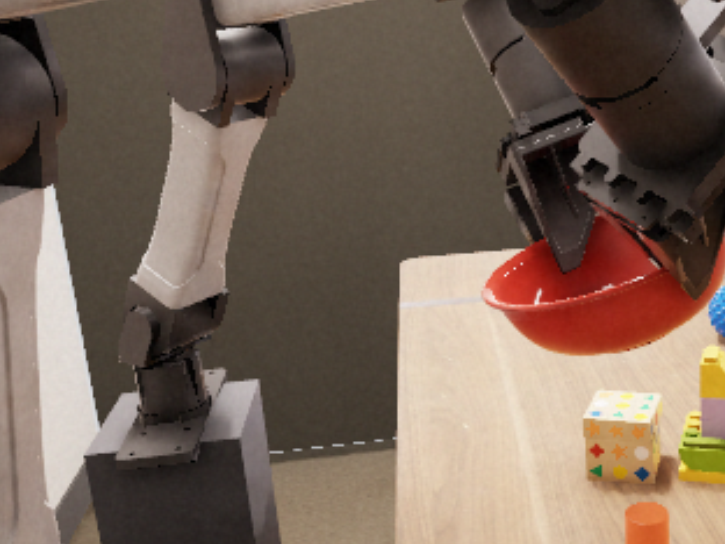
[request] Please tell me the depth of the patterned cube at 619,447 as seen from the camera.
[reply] 31.3 inches
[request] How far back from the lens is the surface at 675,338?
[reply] 42.7 inches
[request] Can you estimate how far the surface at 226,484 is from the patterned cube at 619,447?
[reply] 15.6 inches
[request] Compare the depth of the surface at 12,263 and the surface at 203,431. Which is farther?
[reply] The surface at 203,431
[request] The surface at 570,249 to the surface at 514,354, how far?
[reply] 19.5 inches
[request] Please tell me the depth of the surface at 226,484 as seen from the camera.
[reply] 39.5 inches
